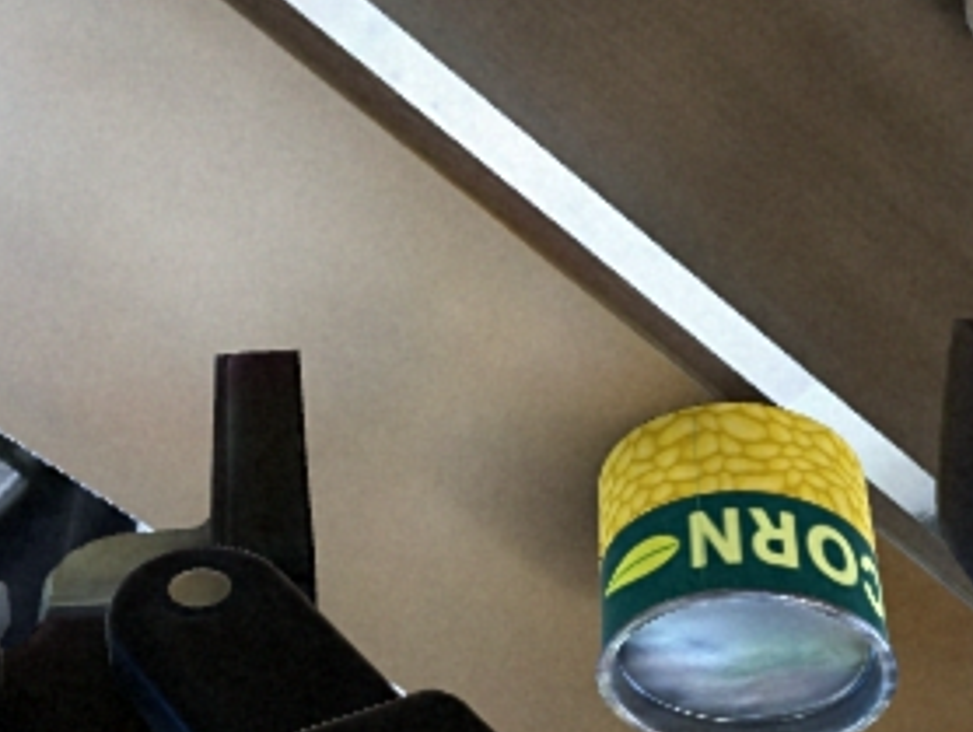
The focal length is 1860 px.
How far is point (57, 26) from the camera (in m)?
0.388
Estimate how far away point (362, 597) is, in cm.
51.3
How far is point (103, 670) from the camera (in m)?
0.121
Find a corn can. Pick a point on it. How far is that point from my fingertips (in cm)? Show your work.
Where the fingertips would meet: pixel (612, 407), depth ≈ 17.0 cm
Corn can: pixel (743, 656), depth ≈ 42.9 cm
Forward = object depth - fingertip depth = 42.9 - 17.0 = 25.9 cm
Right of the fingertips ≈ 7.9 cm
Down from the fingertips ≈ 8.4 cm
Total distance = √(forward² + right² + down²) = √(25.9² + 7.9² + 8.4²) = 28.4 cm
